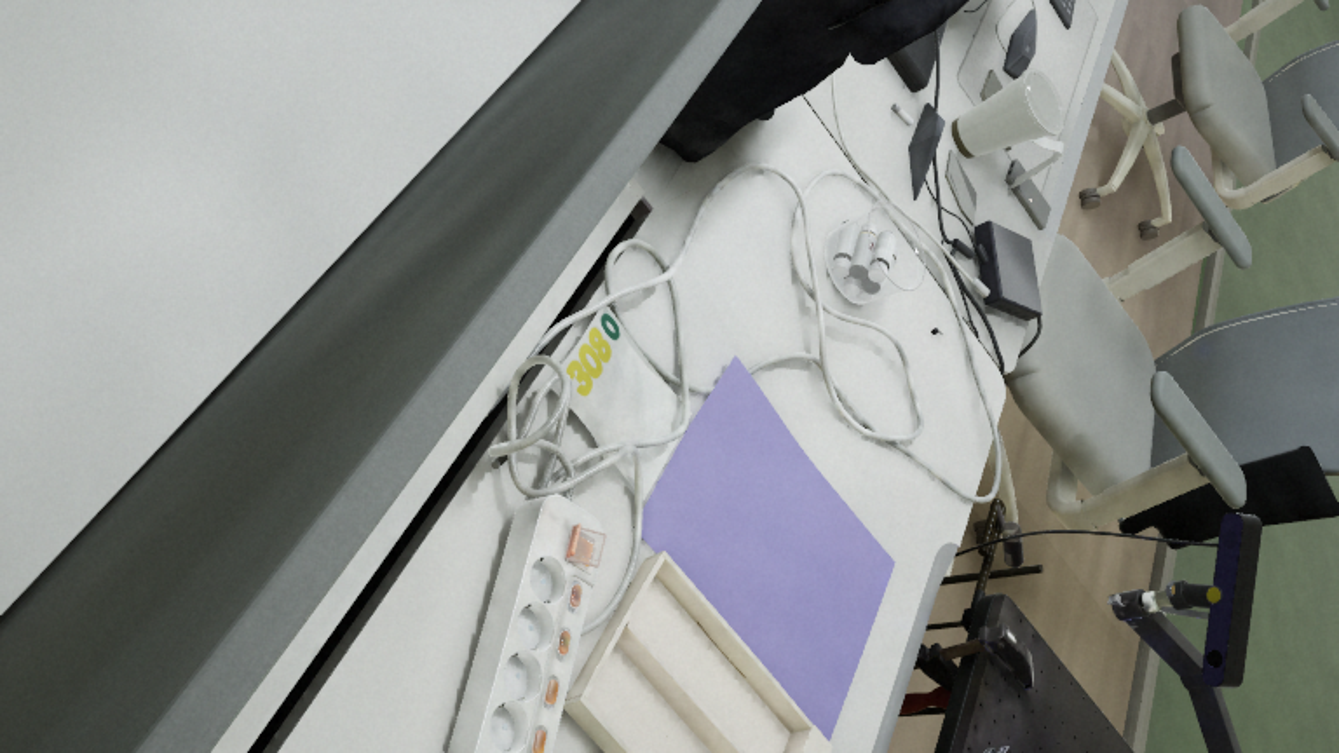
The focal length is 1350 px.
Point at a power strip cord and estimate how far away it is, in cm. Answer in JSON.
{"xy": [569, 469], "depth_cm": 118.0}
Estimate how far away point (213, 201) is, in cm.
103.5
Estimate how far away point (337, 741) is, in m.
0.977
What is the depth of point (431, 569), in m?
1.081
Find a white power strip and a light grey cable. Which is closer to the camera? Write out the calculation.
White power strip: at (534, 680), depth ≈ 107.9 cm
Light grey cable: at (830, 379), depth ≈ 154.7 cm
Comparison: 107.9 < 154.7
Closer: white power strip
